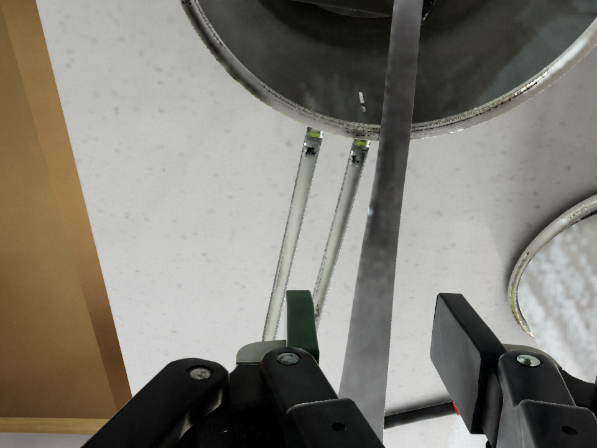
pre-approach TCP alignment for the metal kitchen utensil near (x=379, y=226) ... 0.7 inches to the right and 0.2 inches up.
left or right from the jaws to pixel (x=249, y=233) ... Left.
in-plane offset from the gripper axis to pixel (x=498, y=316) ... 5.9 inches to the right and 4.8 inches down.
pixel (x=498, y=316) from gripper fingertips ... 12.5 inches.
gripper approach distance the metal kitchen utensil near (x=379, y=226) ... 3.1 inches.
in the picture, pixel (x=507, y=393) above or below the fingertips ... Below.
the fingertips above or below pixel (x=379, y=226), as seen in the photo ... Below.
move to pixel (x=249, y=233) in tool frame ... 1.7 inches to the left, 1.8 inches down and 9.1 inches forward.
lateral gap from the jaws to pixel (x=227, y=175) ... 2.2 inches to the left.
